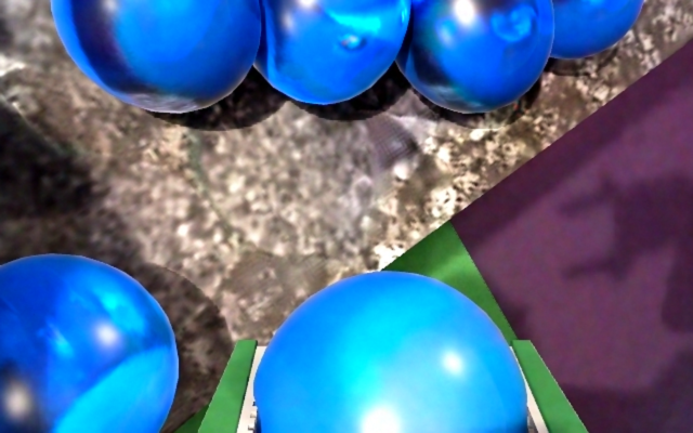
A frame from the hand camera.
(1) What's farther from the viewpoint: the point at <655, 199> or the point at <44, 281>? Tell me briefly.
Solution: The point at <655, 199>, by depth.
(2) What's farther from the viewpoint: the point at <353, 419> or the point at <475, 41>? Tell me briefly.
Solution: The point at <475, 41>, by depth.
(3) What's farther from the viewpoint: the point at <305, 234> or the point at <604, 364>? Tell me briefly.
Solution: The point at <604, 364>, by depth.
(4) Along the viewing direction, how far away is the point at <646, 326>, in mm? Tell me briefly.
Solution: Depth: 1477 mm.
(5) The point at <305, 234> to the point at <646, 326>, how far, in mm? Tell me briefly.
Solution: Best guess: 1337 mm.
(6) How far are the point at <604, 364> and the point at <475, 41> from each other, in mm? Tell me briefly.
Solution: About 1268 mm.
